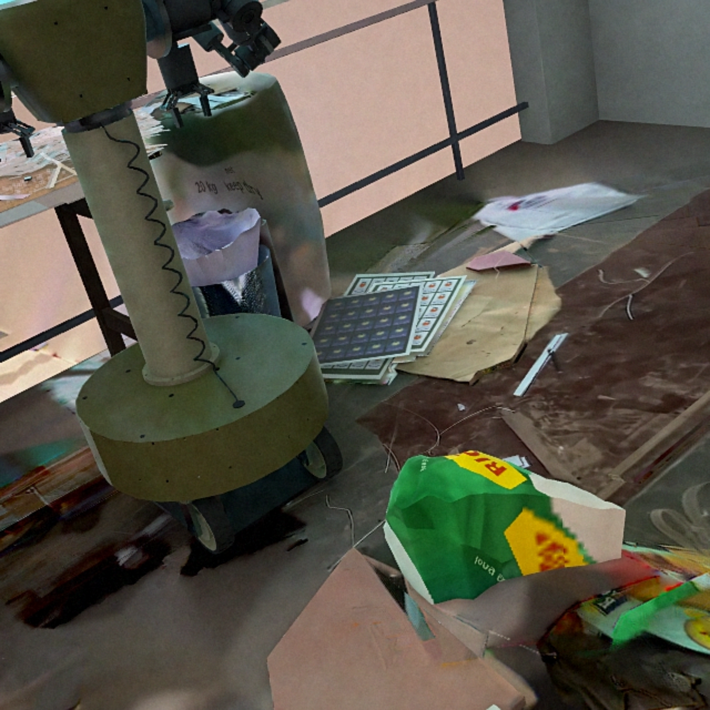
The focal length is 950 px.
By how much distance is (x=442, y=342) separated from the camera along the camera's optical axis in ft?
9.21

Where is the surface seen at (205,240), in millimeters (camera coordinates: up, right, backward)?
(337, -438, -2782)

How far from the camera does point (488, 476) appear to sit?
1.85 meters

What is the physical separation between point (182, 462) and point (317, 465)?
39.7 centimetres

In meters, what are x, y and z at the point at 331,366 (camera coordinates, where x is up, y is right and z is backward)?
(-0.035, -0.071, -2.820)

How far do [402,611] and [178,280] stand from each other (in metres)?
0.88

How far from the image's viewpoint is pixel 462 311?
2956 millimetres

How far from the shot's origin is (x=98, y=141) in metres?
1.95

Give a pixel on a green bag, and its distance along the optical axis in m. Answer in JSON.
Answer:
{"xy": [467, 519], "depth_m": 1.808}

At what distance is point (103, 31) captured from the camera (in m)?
1.87

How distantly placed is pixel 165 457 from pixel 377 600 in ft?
1.76

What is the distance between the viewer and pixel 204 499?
2.10 m

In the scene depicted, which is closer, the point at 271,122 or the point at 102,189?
the point at 102,189

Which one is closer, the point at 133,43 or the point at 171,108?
the point at 133,43

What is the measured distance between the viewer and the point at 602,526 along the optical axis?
1849 millimetres

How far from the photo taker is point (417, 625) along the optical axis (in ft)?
5.98

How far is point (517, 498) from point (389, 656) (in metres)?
0.38

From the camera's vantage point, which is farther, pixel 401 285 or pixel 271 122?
pixel 401 285
